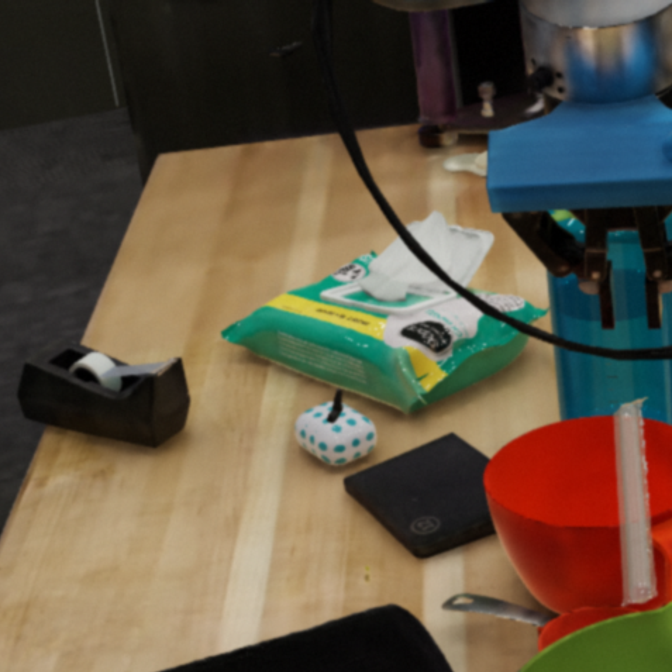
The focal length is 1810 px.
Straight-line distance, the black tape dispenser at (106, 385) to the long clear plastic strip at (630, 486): 0.5 m.
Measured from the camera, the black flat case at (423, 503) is 1.2 m away.
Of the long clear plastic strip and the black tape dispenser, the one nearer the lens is the long clear plastic strip.
